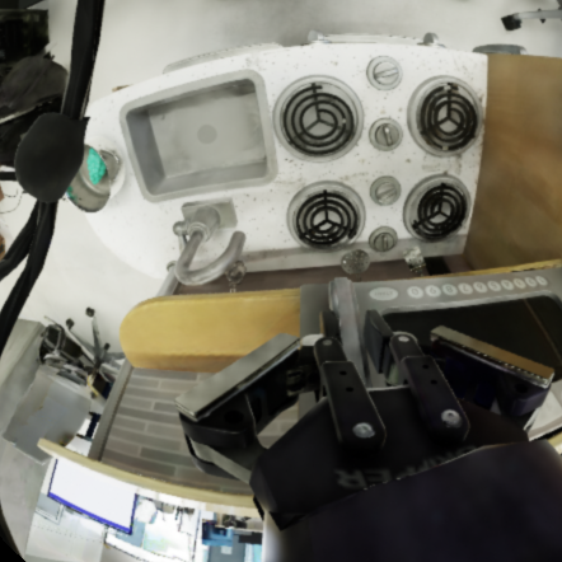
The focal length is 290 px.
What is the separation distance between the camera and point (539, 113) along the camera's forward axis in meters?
0.20

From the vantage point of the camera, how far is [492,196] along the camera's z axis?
14.13 inches

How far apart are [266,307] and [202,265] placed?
0.33m

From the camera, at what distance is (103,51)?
2.220ft

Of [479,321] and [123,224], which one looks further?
[123,224]

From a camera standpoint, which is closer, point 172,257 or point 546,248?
point 546,248

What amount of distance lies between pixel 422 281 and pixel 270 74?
0.34 meters

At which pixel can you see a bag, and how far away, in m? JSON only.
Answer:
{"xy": [33, 89], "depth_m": 0.545}

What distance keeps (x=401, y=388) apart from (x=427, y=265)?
0.47 metres

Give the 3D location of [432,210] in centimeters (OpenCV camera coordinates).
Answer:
(25.7, -11.6, 42.7)

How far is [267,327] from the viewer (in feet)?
0.95

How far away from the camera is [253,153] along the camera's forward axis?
0.47 meters

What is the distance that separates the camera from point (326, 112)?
13.54 inches

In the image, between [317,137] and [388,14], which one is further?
[388,14]

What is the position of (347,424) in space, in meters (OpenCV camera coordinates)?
(0.017, 0.038, 0.068)

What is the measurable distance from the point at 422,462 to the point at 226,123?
1.682 ft

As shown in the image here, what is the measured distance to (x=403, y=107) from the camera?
0.34m

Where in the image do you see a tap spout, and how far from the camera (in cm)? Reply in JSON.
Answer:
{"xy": [205, 276], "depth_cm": 31.9}

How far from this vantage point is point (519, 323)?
18.2cm
